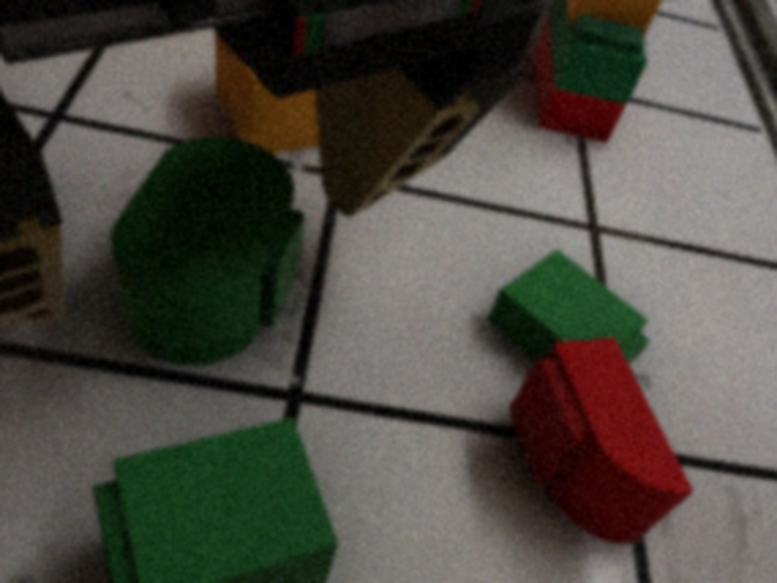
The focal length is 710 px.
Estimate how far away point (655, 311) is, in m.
0.26
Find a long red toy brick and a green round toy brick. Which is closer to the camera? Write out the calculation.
Long red toy brick: pixel (584, 121), depth ≈ 30.4 cm
Green round toy brick: pixel (200, 309), depth ≈ 18.1 cm
Comparison: 18.1 < 30.4
Closer: green round toy brick
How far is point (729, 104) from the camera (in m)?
0.36
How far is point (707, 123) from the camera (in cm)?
34.3
